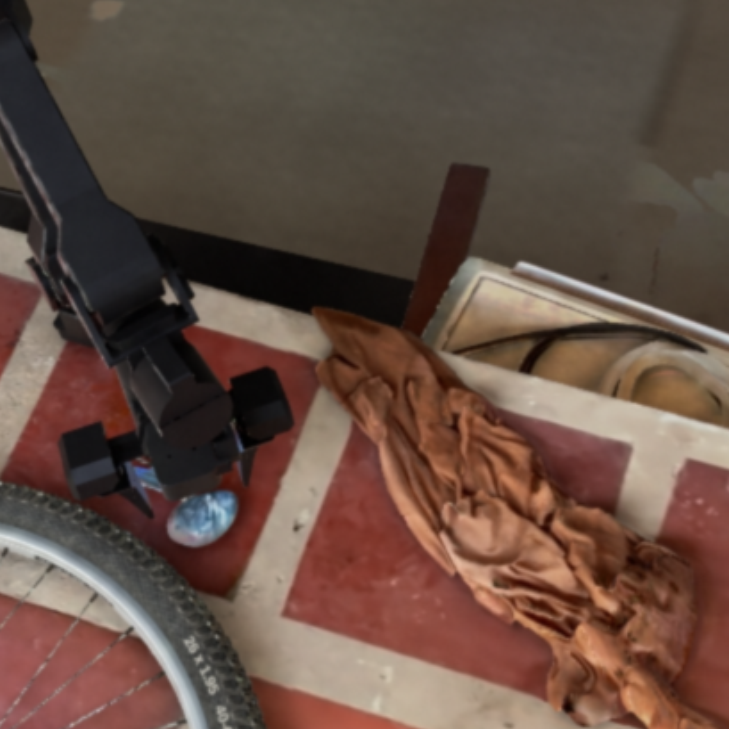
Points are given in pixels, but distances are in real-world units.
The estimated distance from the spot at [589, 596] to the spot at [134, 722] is 38 cm.
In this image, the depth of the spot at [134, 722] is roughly 127 cm.
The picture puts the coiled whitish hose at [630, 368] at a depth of 169 cm.
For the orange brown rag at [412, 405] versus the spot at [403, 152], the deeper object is the spot at [403, 152].
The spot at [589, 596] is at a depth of 126 cm.
